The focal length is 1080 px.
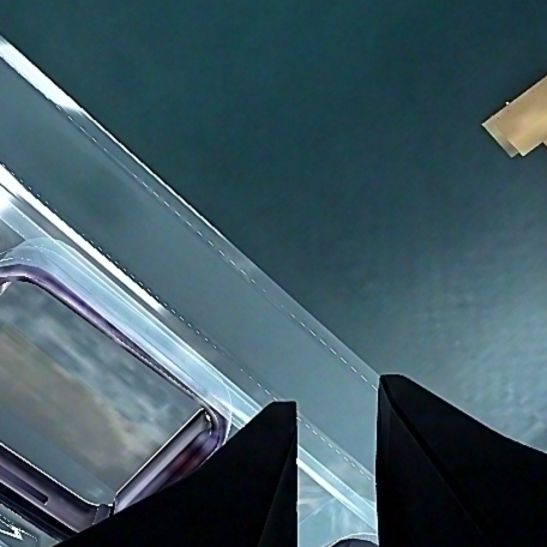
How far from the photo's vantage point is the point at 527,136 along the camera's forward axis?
0.170 metres

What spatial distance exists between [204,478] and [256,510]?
1.0cm

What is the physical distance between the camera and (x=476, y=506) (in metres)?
0.065

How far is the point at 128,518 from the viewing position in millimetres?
73

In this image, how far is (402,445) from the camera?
0.093 meters

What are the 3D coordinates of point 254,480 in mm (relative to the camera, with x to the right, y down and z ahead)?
(-1, 16, 83)

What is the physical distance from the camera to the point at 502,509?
64mm

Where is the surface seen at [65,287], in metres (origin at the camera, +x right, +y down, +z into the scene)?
(-0.033, 0.002, 0.173)

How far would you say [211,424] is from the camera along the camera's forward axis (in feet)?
0.602

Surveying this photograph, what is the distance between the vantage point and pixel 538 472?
0.073 metres

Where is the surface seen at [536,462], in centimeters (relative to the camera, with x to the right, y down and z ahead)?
(1.9, 1.3, 7.6)

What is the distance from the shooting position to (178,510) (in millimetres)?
75

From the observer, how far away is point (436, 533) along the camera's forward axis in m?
0.077
